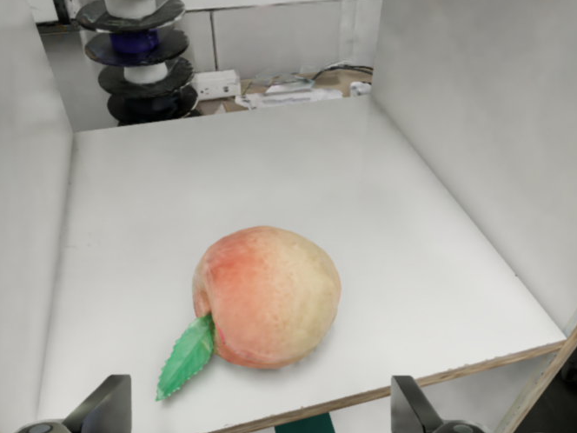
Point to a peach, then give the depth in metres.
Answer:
[239,304], 0.218 metres

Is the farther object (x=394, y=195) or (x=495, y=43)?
(x=394, y=195)

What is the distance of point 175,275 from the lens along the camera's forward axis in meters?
0.309

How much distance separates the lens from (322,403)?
24.7 cm

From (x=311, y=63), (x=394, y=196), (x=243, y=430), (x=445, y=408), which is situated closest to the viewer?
(x=243, y=430)

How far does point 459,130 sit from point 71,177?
0.299m

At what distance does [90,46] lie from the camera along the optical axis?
966mm

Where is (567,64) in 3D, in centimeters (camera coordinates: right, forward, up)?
(14.0, 23.9, 7.6)

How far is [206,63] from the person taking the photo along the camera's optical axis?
1.259 m

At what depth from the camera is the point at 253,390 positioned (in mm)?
252

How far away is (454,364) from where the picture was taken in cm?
26.3

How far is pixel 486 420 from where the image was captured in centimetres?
37.7

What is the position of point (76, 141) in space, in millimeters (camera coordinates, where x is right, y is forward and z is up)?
(-185, 420, 66)

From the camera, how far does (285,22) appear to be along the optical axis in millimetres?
1231

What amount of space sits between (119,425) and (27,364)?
12.0 cm

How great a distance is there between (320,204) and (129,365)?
0.172 metres

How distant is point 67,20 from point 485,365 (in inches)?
44.95

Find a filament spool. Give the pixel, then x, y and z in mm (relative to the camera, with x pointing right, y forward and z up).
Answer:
[121, 108], at (-366, 1045, 237)

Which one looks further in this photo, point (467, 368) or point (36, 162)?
point (36, 162)
